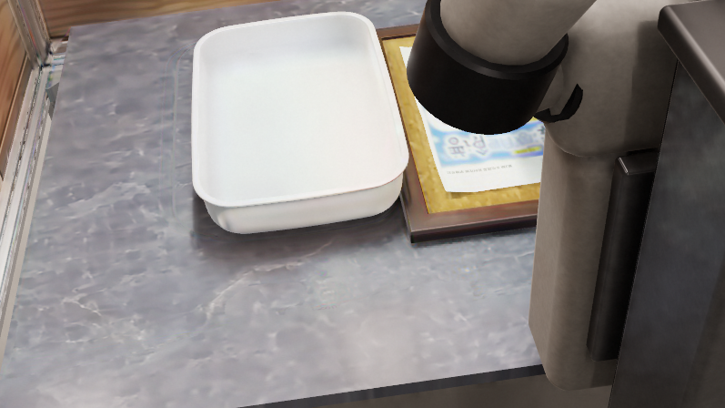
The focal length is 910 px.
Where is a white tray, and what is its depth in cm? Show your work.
Pixel: (256, 166)
Edge pixels: (192, 136), (397, 107)
Span in the image = sqrt((397 - 192)^2 + (136 - 107)^2) = 207 px
True span ≈ 25.2 cm
Distance from the camera = focal length * true span / span in the image = 910 * 25.2 / 207 = 110.8 cm
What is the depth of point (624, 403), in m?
0.718
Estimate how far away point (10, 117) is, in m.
1.313
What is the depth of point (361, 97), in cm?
122.6
